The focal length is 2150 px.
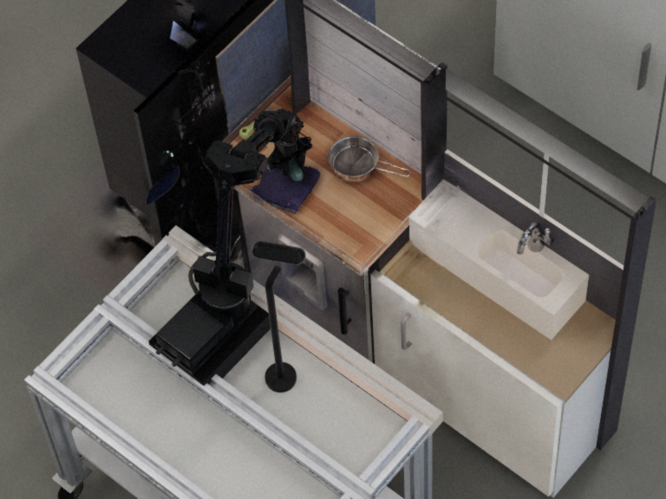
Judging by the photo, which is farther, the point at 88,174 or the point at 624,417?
the point at 88,174

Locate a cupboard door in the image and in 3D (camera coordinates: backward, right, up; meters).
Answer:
[519, 412], at (-4.197, 0.363, -0.319)

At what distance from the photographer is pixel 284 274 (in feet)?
14.528

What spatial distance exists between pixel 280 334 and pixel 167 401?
25.3cm

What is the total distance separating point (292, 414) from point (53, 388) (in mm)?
454

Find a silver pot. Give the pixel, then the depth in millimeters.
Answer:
(348,151), 4267 millimeters

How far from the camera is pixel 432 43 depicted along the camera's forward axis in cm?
503.7

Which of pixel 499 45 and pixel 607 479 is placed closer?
pixel 607 479

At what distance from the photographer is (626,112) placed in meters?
4.661

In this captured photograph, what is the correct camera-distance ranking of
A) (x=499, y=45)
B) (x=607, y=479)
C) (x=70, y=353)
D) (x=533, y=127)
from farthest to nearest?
(x=499, y=45) → (x=607, y=479) → (x=70, y=353) → (x=533, y=127)

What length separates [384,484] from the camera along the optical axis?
3.931 metres

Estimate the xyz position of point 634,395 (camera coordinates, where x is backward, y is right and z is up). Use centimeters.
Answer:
(-454.8, 63.7, -30.9)

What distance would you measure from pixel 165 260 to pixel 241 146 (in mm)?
404

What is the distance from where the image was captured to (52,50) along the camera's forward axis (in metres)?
5.070

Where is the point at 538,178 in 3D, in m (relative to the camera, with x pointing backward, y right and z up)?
(-4.835, 0.463, 0.161)

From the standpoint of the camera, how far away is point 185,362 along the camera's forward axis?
399.3 centimetres

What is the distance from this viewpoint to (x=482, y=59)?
5009mm

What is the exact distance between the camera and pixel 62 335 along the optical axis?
15.341 ft

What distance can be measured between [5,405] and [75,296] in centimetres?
29.5
